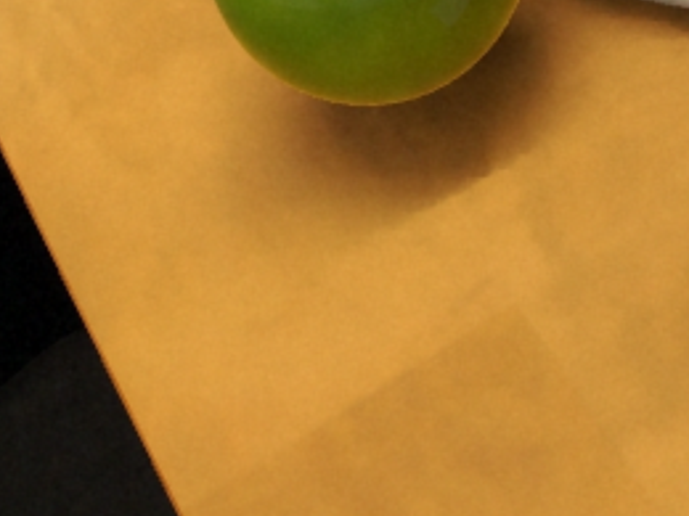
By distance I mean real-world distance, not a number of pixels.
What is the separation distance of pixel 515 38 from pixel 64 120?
0.347 ft

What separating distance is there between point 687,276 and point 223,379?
0.306ft

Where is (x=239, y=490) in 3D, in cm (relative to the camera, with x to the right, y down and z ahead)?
(-1.9, 4.2, 61.1)

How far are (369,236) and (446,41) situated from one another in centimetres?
4.1

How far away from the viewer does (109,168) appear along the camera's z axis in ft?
2.28

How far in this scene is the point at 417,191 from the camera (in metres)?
0.65

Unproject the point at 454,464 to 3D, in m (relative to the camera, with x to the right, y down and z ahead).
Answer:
(0.019, 0.036, 0.592)

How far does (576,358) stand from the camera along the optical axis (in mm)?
597

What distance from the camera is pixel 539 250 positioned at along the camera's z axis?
24.44 inches

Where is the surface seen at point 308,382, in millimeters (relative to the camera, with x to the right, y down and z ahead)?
(-7, 23, 623)

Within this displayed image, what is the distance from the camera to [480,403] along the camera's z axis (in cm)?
60.0

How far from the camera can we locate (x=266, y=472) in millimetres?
612

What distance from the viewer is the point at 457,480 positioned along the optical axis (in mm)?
589

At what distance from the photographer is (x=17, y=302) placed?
2.06m

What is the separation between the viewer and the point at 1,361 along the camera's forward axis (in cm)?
207.2
